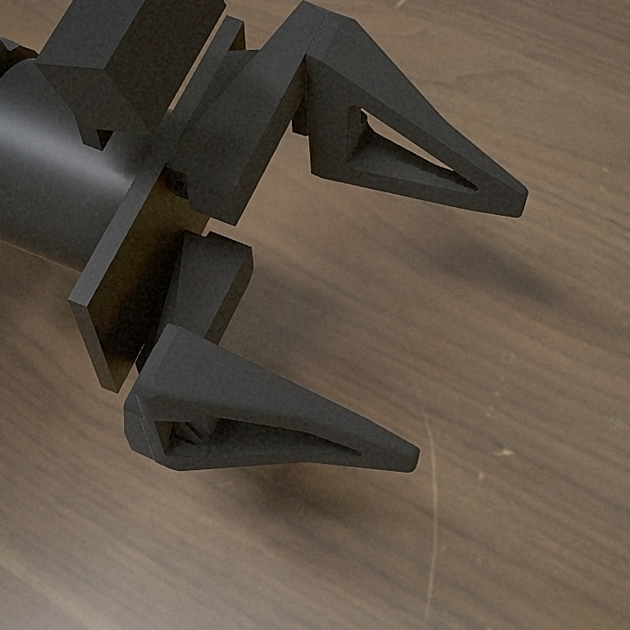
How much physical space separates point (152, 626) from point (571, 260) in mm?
205

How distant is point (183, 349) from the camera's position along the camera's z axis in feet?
1.151

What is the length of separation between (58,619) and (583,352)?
0.210 m

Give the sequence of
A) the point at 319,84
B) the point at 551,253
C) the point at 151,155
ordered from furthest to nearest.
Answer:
the point at 551,253, the point at 319,84, the point at 151,155

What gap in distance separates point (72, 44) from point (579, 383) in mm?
244

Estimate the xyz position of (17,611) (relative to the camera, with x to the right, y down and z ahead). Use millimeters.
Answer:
(-105, 105, 472)

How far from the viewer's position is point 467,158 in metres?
0.399

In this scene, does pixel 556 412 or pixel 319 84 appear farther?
pixel 556 412

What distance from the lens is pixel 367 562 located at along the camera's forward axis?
461mm

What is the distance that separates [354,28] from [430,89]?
0.530ft

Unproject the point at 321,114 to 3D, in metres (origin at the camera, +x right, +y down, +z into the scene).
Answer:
(0.002, -0.063, 0.417)

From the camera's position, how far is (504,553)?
1.495ft

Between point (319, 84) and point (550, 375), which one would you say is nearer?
point (319, 84)

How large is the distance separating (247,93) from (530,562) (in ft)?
0.610

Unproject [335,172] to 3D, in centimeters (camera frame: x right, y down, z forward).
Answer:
(0.7, -4.7, 44.4)

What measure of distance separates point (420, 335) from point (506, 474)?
6.4cm

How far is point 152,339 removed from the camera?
422 mm

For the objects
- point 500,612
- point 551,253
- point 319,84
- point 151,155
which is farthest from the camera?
point 551,253

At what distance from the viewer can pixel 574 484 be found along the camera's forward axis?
464 mm

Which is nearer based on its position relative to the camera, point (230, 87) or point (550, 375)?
point (230, 87)

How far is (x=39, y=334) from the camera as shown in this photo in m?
0.526

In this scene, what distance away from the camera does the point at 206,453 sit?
15.39 inches

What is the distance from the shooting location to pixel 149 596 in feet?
1.534
